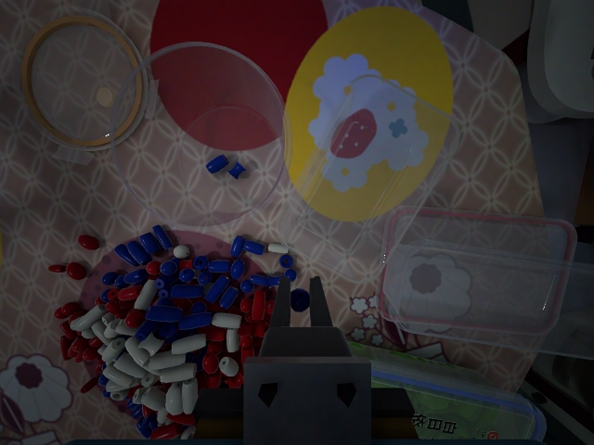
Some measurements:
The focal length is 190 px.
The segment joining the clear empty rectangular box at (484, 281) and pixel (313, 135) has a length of 262 mm.
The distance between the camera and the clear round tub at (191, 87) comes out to 194 mm.
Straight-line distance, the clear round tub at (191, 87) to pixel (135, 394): 337 mm.
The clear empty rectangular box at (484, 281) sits 223 mm from the camera.
